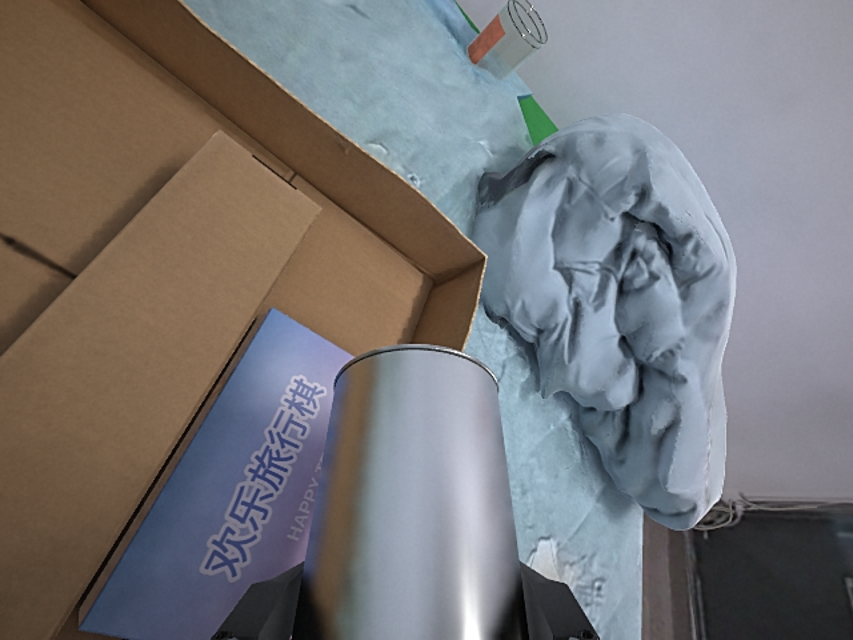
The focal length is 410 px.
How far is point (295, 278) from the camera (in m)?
0.33
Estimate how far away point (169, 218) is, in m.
0.22
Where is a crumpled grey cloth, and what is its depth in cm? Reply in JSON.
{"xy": [572, 248], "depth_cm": 45.3}
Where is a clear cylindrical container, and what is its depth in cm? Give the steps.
Location: (501, 58)
Edge pixels: (481, 67), (537, 12)
Size in pixels = √((537 - 481)² + (67 - 12)²) = 78 px
Actual size ≈ 11.7 cm
Distance from the camera = focal length · actual size / size in pixels = 410 · 11.7 / 78 = 61.5 cm
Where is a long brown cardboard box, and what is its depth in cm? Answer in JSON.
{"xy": [173, 268], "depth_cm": 21.9}
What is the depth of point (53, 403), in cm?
17.7
